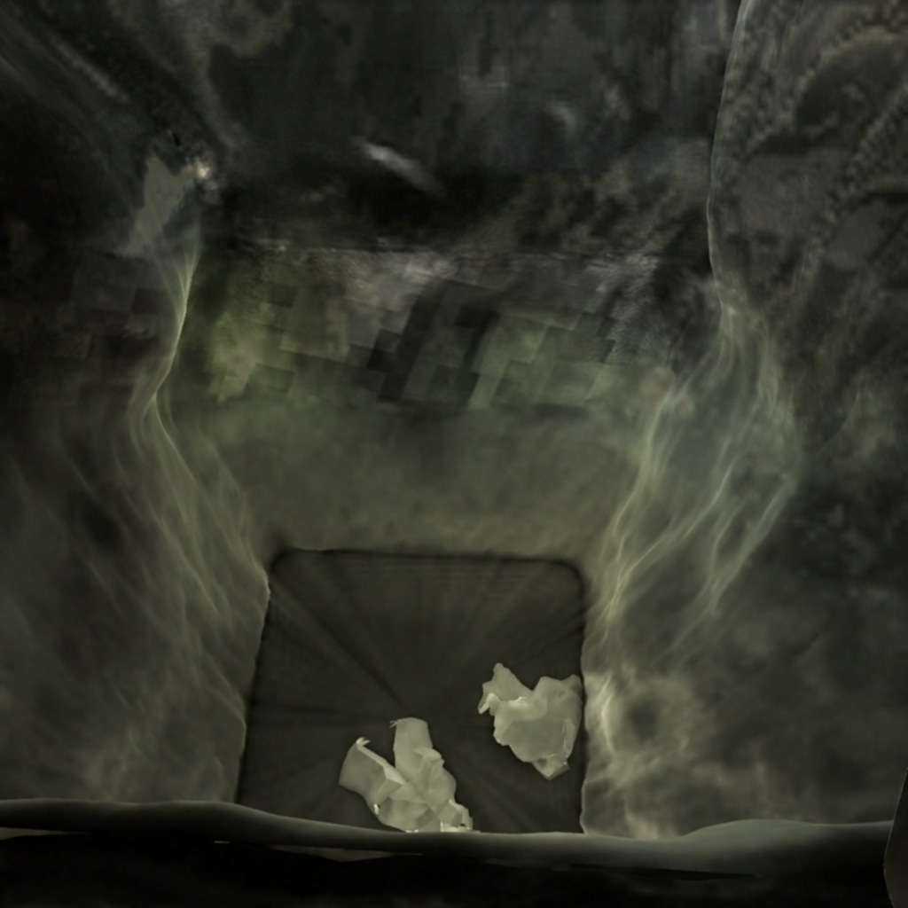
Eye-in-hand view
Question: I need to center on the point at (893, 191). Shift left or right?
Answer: Right.

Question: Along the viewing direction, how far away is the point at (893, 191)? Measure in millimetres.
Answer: 281 mm.

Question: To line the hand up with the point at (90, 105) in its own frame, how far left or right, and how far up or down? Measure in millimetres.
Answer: 134 mm to the left, then 25 mm down.

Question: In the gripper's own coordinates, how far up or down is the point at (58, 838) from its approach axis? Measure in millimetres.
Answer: 41 mm down.

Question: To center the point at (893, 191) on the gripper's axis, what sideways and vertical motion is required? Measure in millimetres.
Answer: 127 mm to the right, then 18 mm down.

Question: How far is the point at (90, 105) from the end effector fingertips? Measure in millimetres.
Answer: 388 mm.

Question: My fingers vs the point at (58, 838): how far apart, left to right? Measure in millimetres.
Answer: 36 mm to the left.

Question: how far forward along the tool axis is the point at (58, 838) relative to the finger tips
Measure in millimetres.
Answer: 16 mm.

